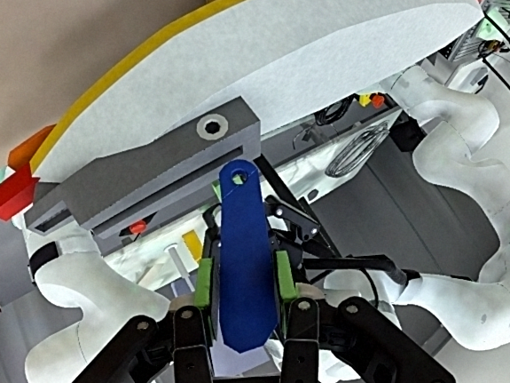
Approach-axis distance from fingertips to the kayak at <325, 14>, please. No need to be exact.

Still 7 cm.

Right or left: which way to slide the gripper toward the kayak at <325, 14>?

Right, I think.

